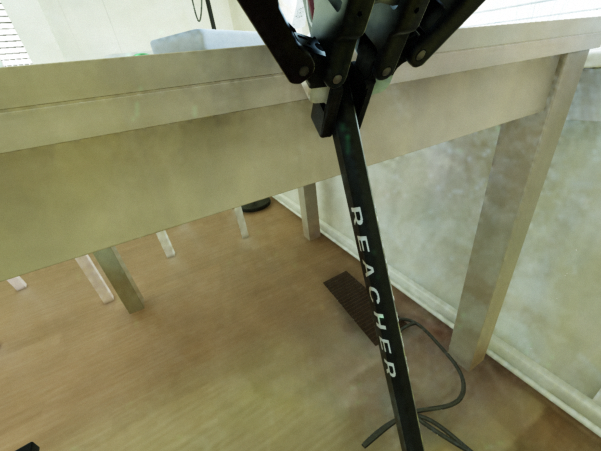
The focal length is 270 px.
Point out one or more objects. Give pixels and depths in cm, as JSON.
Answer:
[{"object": "chair", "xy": [97, 284], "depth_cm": 107.8}]

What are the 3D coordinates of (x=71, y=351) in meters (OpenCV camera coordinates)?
(-0.786, 0.432, 0.924)

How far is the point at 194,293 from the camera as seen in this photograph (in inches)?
43.70

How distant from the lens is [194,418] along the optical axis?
0.69 meters

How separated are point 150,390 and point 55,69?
0.89 metres

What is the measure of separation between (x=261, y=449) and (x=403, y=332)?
0.50 meters

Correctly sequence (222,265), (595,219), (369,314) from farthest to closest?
(222,265) → (369,314) → (595,219)

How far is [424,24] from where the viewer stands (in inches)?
5.65

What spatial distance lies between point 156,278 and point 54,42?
3.942 ft

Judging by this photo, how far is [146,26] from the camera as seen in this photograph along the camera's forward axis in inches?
55.54

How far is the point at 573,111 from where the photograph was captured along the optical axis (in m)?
0.45

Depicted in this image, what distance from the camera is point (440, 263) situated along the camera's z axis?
2.673 feet

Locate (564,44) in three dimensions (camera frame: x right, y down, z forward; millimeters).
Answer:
(327, -224, 336)

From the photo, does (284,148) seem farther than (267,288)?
No

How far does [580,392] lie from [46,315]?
1.73 meters

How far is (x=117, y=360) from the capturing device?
87.0 cm

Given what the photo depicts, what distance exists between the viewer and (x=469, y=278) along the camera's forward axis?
2.005 ft

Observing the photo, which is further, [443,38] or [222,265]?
[222,265]
